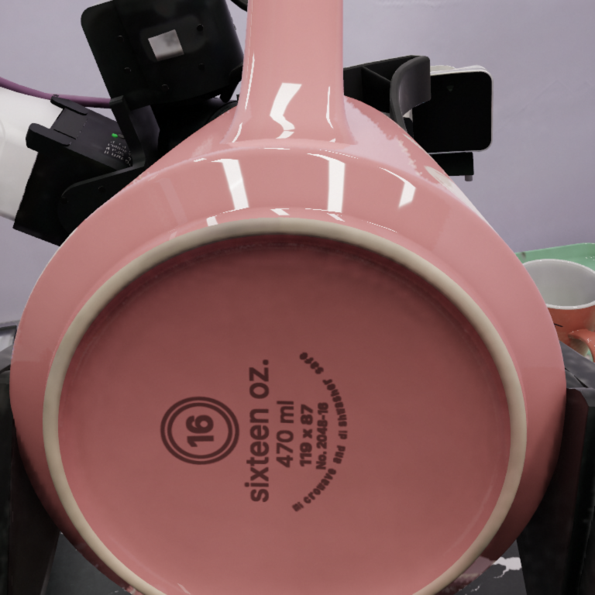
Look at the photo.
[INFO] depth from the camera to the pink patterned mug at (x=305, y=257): 0.093 meters
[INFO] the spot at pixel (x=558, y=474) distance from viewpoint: 0.107 meters
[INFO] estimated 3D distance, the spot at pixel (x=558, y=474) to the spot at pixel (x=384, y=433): 0.028 meters
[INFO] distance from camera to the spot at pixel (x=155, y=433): 0.106 meters
